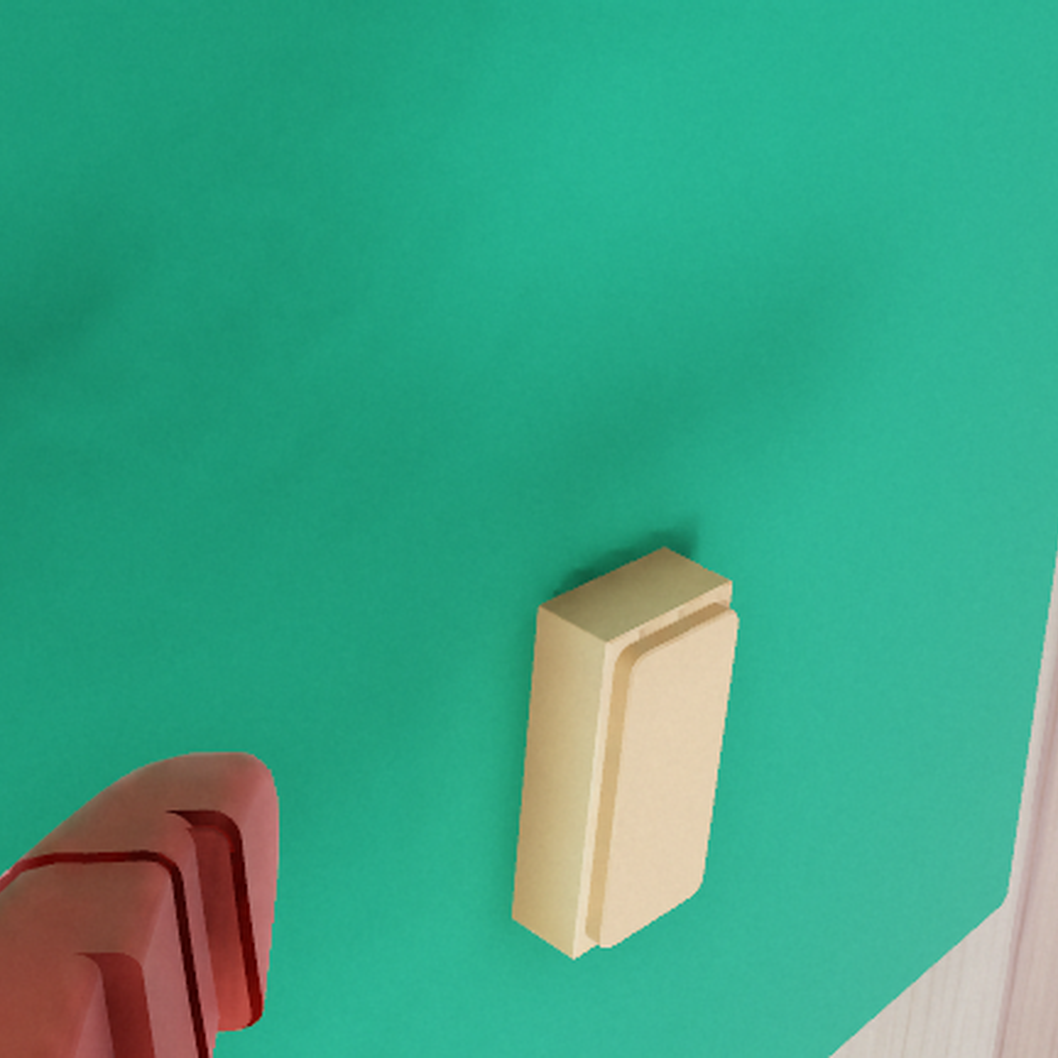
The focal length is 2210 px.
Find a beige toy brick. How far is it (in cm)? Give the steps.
Location: (611, 723)
Edge pixels: (609, 947), (642, 556)
Size in pixels = sqrt((642 - 609)**2 + (947 - 556)**2) = 392 px
Actual size ~ 3.4 cm
Depth = focal length * actual size / size in pixels = 2210 * 3.4 / 392 = 19.2 cm
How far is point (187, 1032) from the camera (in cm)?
9.6
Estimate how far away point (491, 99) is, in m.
0.152
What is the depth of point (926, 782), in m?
0.247
